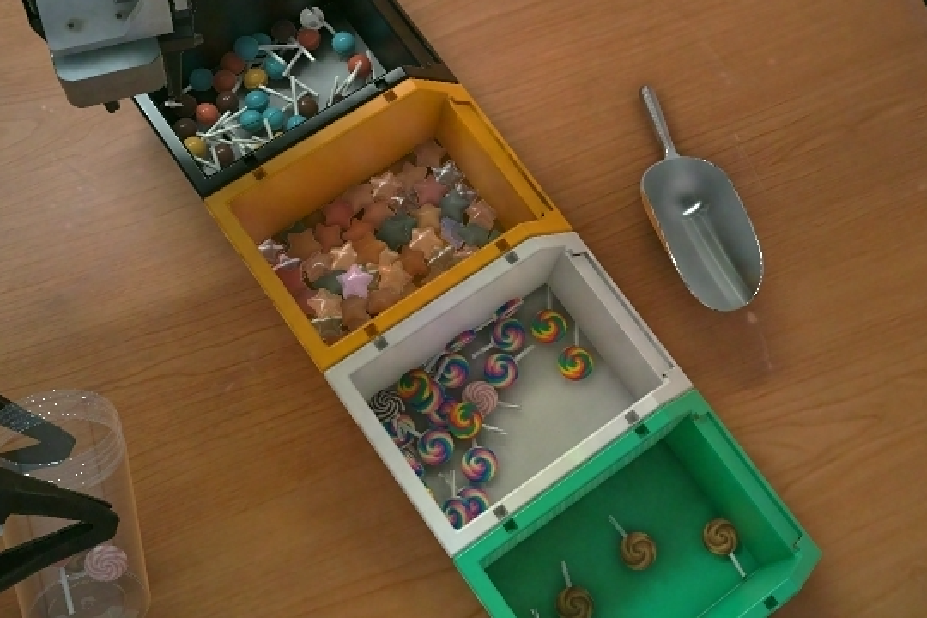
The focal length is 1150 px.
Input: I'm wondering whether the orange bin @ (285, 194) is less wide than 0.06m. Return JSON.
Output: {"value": false}
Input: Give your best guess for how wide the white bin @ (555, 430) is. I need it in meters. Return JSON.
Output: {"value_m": 0.120}
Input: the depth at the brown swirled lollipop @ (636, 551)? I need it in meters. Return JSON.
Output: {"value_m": 0.674}
